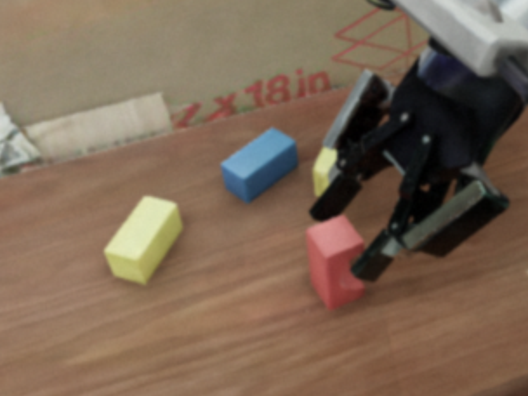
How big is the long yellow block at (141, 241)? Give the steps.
True size ≈ 6.7 cm
Edges: (119, 276), (169, 201)
Size in pixels = sqrt((169 - 119)^2 + (276 - 201)^2) = 90 px
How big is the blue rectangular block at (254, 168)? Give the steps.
True size ≈ 6.8 cm
Edges: (227, 189), (293, 139)
Size in pixels = sqrt((293 - 227)^2 + (189 - 139)^2) = 83 px
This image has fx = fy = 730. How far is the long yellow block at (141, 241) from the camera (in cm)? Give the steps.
Distance = focal length * true size / size in pixels = 730 * 6.7 / 90 = 54.3 cm
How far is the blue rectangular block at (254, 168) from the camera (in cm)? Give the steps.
Distance = focal length * true size / size in pixels = 730 * 6.8 / 83 = 59.8 cm
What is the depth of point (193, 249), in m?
0.570
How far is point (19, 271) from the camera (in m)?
0.563
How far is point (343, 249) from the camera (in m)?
0.483
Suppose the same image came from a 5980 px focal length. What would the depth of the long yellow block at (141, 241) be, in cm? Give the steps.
Distance = focal length * true size / size in pixels = 5980 * 6.7 / 90 = 445.2 cm
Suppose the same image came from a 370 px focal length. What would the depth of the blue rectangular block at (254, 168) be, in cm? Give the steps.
Distance = focal length * true size / size in pixels = 370 * 6.8 / 83 = 30.3 cm
